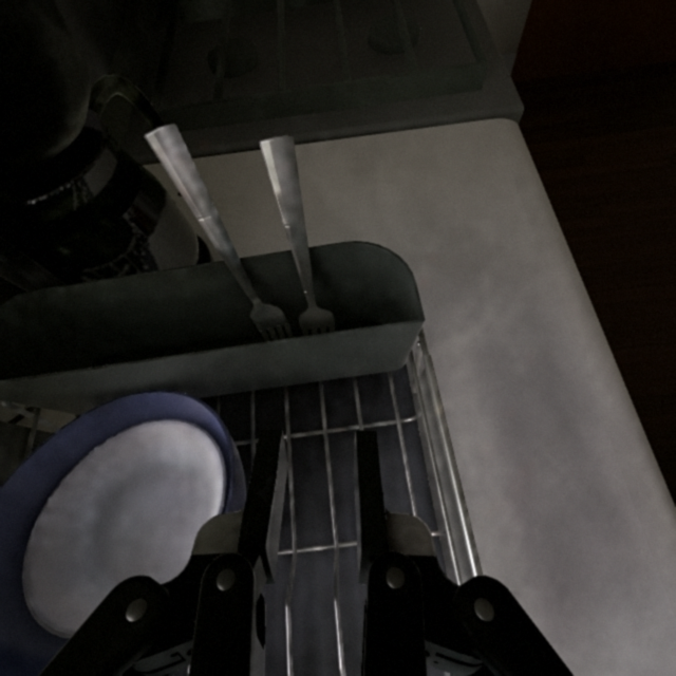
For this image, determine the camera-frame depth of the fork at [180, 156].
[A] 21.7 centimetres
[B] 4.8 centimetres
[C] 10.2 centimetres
A
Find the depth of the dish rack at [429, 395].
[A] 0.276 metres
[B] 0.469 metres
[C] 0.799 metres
A
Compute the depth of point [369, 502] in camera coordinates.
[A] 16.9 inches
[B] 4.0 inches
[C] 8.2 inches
B
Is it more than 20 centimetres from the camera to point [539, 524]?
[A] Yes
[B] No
A
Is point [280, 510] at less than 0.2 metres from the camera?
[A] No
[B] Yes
B
